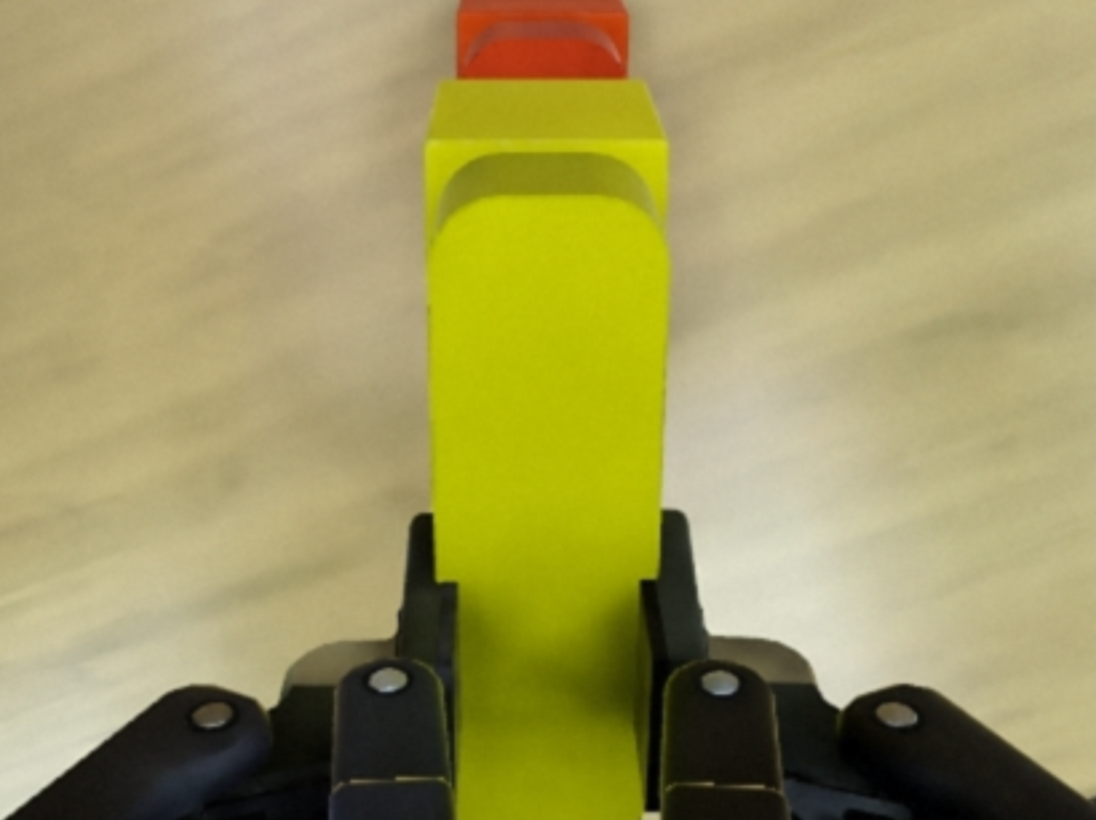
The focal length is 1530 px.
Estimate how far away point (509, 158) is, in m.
0.189
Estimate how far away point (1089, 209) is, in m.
0.325
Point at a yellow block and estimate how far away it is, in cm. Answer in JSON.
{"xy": [522, 217], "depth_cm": 17.4}
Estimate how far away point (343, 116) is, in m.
0.319
